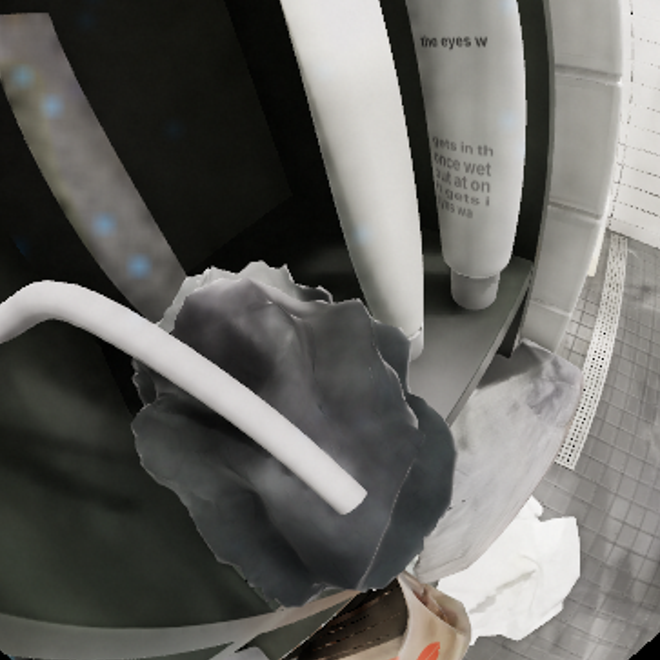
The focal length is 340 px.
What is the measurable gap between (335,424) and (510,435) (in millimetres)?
196

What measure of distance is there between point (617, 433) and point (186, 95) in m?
0.971

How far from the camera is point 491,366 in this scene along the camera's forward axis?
0.220m

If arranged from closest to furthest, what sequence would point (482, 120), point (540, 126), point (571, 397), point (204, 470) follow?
point (204, 470)
point (482, 120)
point (540, 126)
point (571, 397)

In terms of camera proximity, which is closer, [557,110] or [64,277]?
[557,110]

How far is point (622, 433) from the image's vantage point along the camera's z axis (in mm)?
571

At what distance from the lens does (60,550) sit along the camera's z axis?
0.038 metres

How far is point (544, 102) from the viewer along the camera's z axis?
0.093 metres

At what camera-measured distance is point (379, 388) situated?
0.060 metres

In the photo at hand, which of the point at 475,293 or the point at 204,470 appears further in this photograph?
the point at 475,293

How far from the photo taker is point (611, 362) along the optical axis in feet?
2.236

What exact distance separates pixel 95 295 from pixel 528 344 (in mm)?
261

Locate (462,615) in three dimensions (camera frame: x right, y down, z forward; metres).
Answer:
(0.177, 0.393, 0.320)

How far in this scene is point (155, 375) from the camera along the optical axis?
2.41 inches

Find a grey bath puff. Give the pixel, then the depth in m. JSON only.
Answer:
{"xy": [275, 453], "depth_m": 0.042}

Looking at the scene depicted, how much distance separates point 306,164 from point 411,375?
0.173 metres

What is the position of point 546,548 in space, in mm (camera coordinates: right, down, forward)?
(408, 436, 464)

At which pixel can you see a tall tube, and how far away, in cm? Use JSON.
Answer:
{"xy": [131, 255], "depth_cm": 11.7}

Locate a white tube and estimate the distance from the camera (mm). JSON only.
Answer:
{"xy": [346, 86], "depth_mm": 59}

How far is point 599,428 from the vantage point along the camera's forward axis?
605 mm
